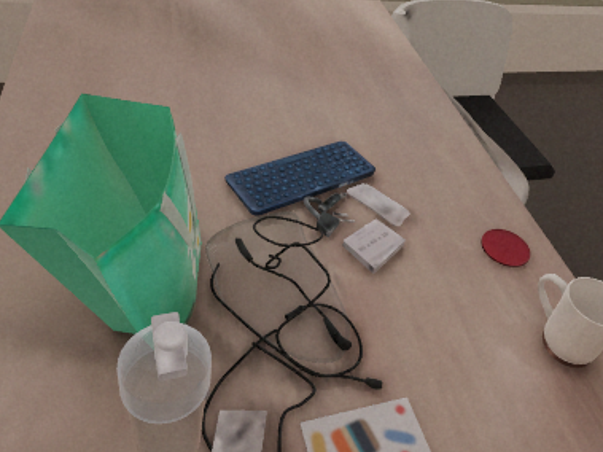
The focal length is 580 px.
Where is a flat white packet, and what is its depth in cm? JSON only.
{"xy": [389, 210], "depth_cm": 103.8}
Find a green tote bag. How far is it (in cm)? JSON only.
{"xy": [99, 222], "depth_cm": 77.4}
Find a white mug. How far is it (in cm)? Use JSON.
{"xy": [600, 312], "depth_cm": 85.6}
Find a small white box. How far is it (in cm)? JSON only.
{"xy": [377, 239], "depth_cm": 97.0}
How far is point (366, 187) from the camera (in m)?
1.083
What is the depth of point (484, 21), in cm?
191.7
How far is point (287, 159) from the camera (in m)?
1.104
